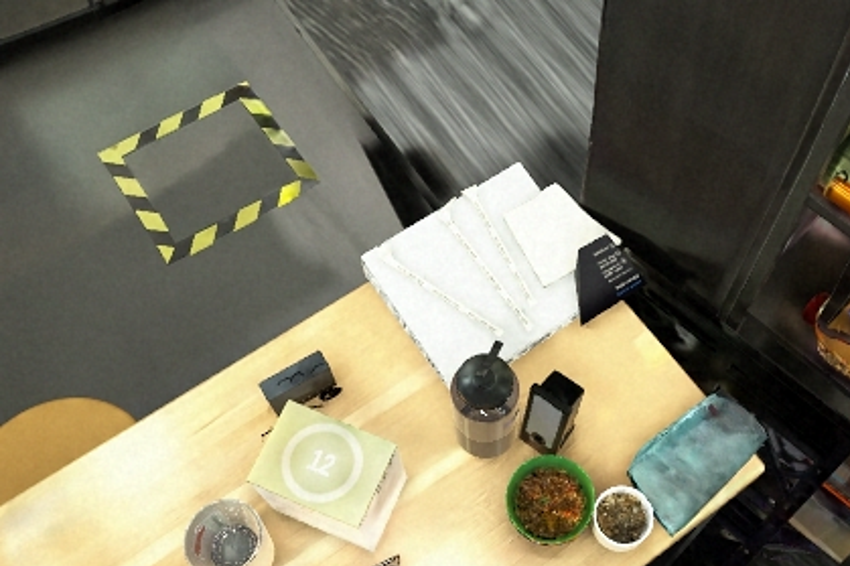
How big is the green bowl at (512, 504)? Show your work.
Real size ≈ 11.9 cm
Edges: (519, 468), (582, 531)
Size in pixels = √((582 − 519)² + (531 − 468)²) = 89 px
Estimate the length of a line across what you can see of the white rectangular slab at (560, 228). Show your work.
Real size ≈ 11.8 cm
Edges: (523, 251), (586, 213)
Size in pixels = √((586 − 523)² + (251 − 213)²) = 74 px
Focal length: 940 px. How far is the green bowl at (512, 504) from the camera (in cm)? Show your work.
Depth = focal length × real size ÷ size in pixels = 940 × 11.9 ÷ 89 = 125.7 cm
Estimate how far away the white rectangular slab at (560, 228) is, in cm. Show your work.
Depth = focal length × real size ÷ size in pixels = 940 × 11.8 ÷ 74 = 149.9 cm
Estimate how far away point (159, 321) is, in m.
2.507
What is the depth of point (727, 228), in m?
1.606
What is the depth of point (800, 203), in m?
1.430
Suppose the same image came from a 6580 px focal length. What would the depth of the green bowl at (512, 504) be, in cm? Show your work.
Depth = focal length × real size ÷ size in pixels = 6580 × 11.9 ÷ 89 = 879.8 cm
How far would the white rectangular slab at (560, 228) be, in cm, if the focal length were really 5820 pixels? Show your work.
Depth = focal length × real size ÷ size in pixels = 5820 × 11.8 ÷ 74 = 928.1 cm
